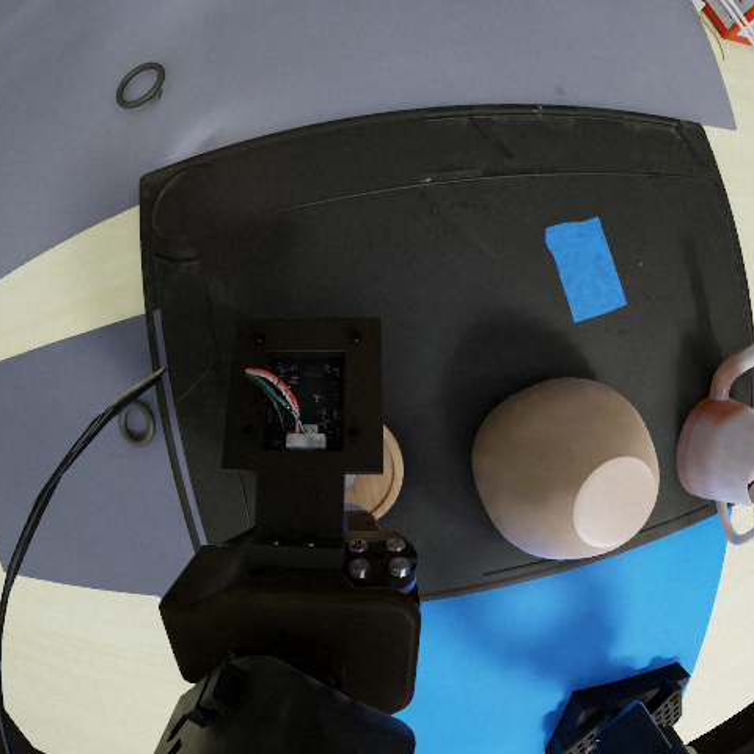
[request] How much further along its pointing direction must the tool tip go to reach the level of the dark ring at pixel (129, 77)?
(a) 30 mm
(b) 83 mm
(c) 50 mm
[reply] (a) 30 mm
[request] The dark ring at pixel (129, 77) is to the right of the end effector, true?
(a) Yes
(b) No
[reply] (b) No
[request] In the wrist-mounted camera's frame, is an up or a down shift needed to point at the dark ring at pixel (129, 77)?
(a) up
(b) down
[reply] (a) up
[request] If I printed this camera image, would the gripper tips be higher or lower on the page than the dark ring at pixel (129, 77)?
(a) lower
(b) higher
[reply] (a) lower
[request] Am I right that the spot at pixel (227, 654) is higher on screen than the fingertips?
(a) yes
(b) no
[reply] (b) no
